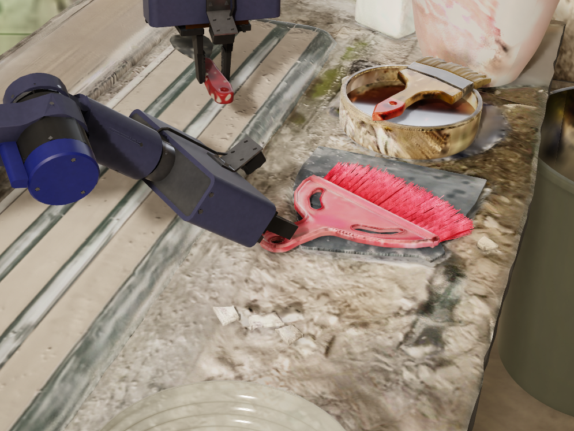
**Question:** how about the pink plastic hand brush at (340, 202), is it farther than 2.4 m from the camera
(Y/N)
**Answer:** N

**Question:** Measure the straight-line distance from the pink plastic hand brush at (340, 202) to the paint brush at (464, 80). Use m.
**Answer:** Close to 0.29 m.

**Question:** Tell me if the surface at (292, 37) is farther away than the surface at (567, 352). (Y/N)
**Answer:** N

